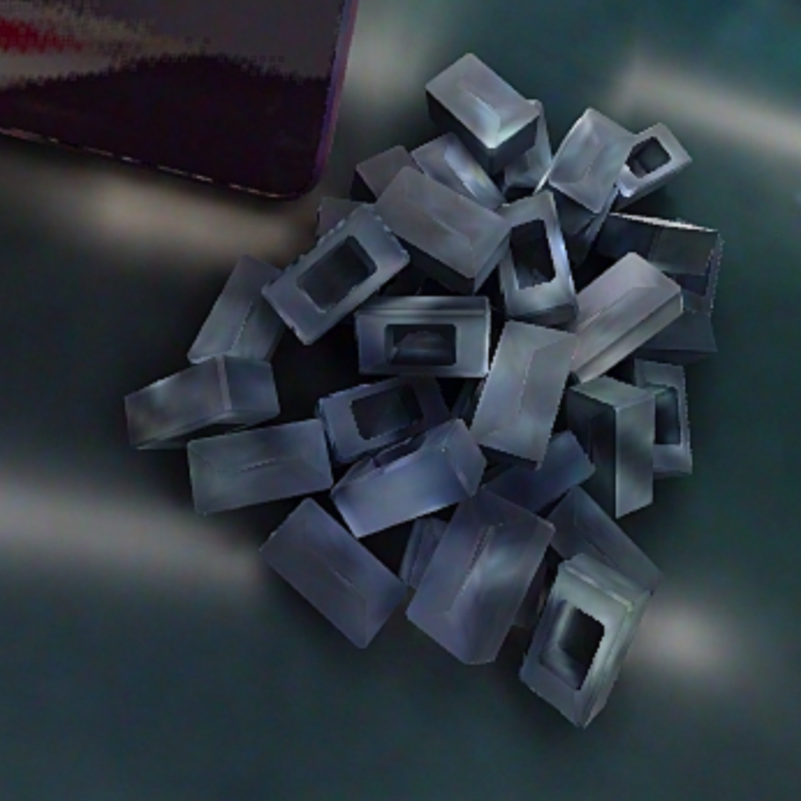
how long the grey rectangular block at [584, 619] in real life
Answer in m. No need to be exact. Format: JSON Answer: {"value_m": 0.02}
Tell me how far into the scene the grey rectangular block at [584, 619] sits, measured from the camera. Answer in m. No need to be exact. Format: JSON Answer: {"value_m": 0.07}
